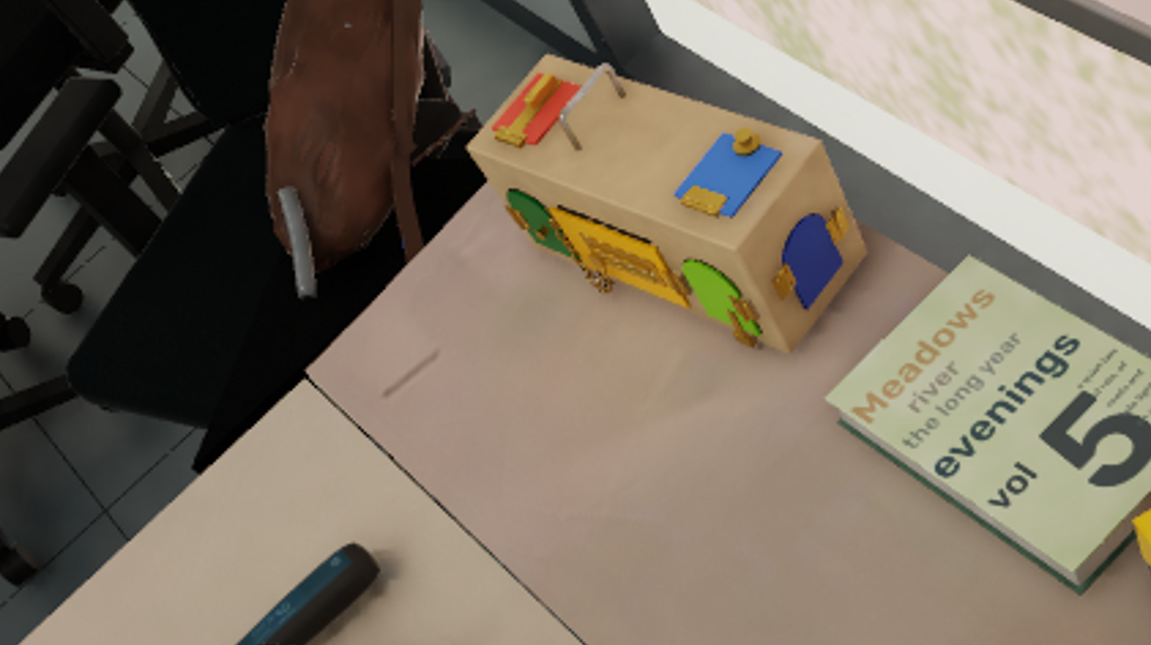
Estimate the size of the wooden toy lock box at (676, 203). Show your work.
Real size ≈ 33.2 cm
Opposite edges: (481, 131), (855, 269)
Apparent size = √((855 − 481)² + (269 − 131)²) = 399 px
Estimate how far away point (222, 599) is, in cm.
130.0
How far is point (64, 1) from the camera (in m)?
2.41
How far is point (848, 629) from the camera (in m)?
1.08
